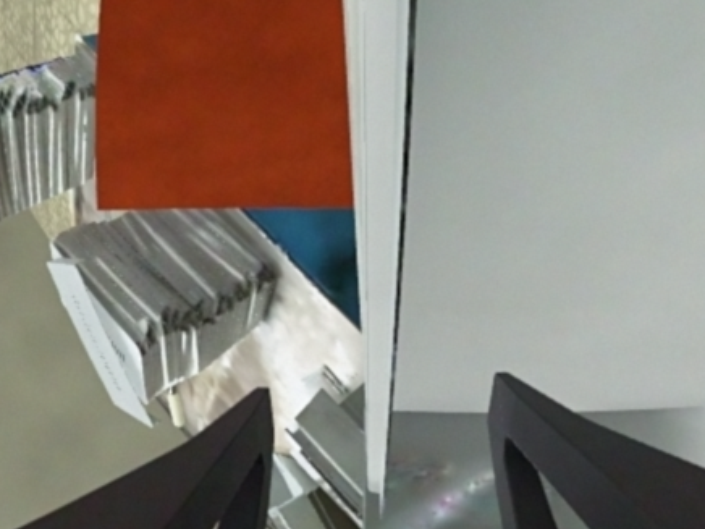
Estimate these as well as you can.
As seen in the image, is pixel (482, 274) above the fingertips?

yes

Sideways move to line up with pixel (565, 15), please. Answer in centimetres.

right by 3.4

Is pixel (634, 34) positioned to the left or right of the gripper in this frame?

right

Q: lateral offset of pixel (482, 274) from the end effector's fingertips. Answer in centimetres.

right by 3.0

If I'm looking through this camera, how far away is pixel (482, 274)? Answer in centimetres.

15.5

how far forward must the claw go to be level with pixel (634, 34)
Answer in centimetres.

1.0

